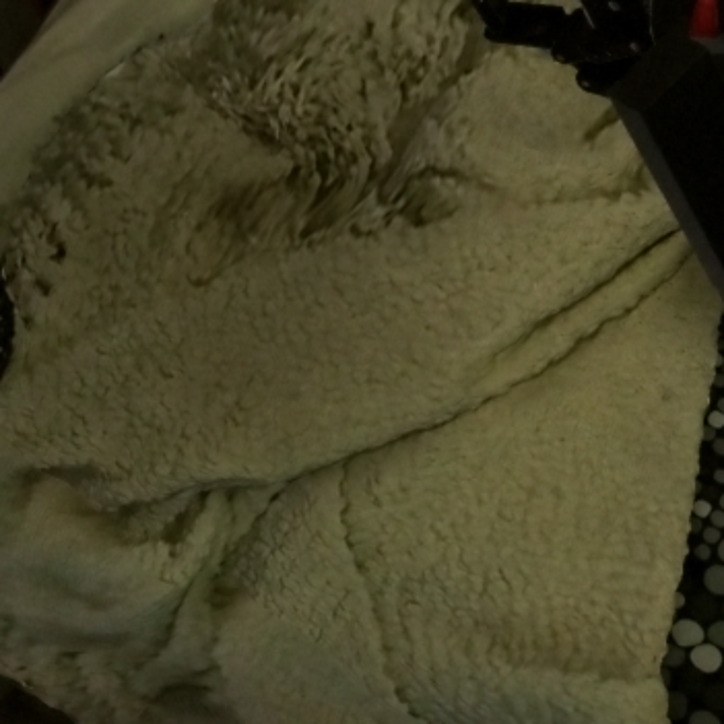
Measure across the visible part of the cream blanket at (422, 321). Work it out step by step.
Real span ≈ 55.1 cm
Opposite edges: (28, 175), (703, 426)
Span in the image = √((703 - 28)² + (426 - 175)²) = 720 px
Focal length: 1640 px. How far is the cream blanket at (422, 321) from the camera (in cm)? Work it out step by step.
Depth = focal length × real span / span in the image = 1640 × 55.1 / 720 = 125.5 cm
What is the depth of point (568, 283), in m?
1.173
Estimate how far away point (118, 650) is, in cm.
128.3
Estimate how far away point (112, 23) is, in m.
1.383
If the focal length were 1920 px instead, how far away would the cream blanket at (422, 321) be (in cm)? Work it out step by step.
Depth = focal length × real span / span in the image = 1920 × 55.1 / 720 = 146.9 cm
